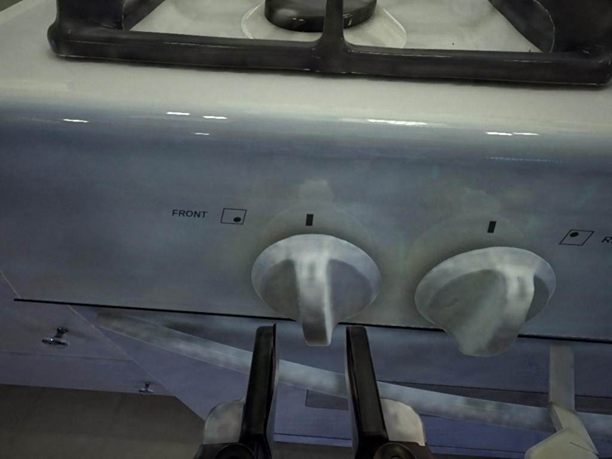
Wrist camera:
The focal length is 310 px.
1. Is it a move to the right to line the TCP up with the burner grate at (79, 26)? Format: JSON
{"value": false}
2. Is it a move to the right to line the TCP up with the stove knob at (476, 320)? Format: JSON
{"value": true}
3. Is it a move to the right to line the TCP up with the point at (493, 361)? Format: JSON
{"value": true}
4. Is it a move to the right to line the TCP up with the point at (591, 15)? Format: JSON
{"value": true}
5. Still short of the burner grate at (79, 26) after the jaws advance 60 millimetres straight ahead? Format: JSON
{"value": true}
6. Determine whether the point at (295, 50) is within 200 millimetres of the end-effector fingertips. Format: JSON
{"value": true}
